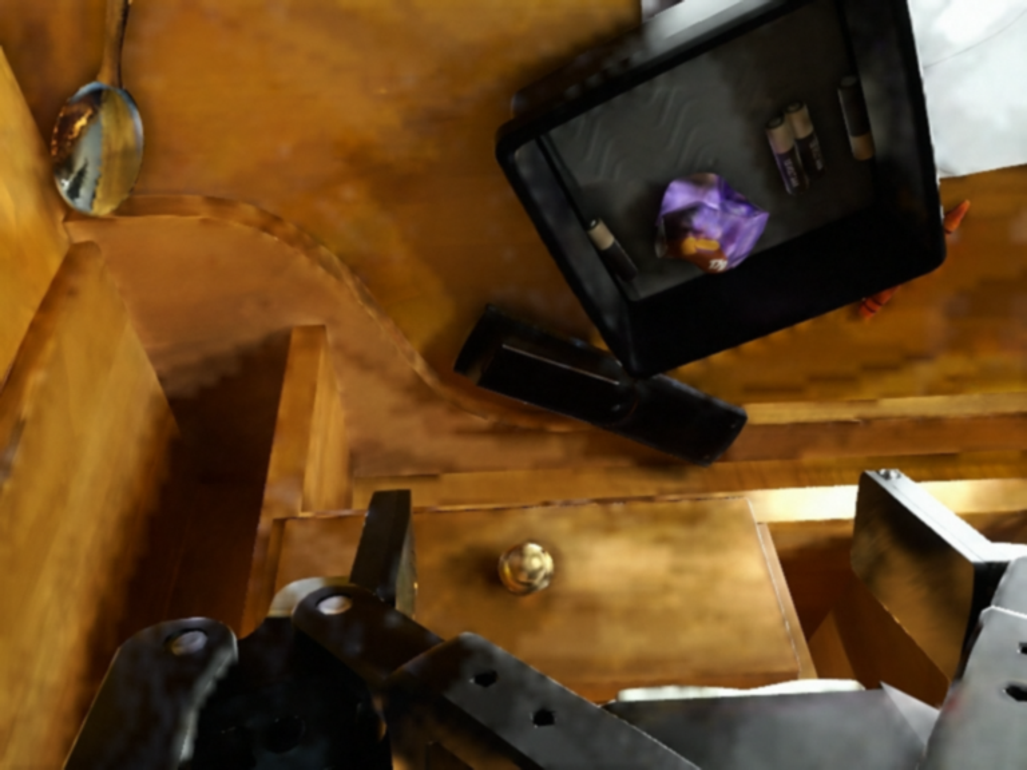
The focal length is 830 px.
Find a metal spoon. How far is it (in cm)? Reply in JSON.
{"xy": [95, 157], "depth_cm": 39.1}
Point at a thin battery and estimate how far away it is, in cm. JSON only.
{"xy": [629, 274], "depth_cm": 45.1}
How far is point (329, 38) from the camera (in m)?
0.366
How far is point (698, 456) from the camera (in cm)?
54.6
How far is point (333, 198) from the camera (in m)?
0.426
